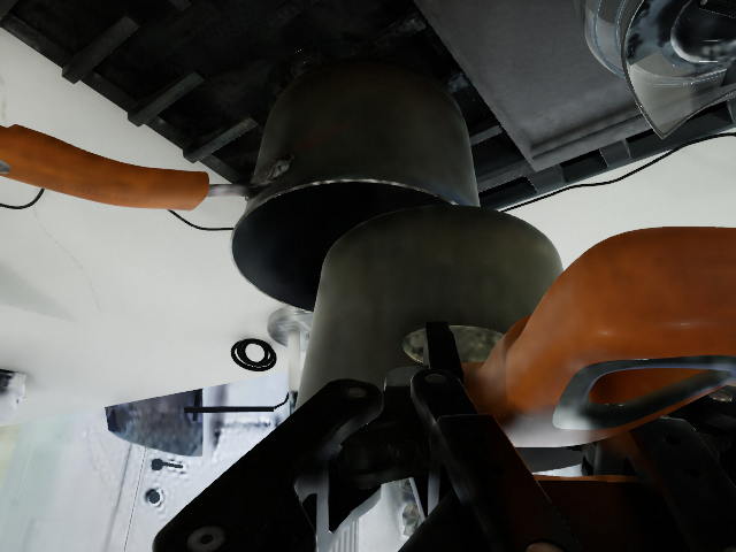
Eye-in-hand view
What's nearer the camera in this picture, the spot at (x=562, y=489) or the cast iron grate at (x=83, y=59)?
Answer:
the spot at (x=562, y=489)
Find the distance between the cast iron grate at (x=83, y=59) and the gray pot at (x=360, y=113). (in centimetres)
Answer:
about 22.0 cm
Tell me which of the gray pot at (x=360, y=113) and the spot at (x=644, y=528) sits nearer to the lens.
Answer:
the spot at (x=644, y=528)
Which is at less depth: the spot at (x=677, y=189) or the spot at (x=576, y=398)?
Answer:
the spot at (x=576, y=398)
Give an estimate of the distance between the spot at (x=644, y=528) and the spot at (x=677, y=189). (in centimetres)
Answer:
about 57.8 cm
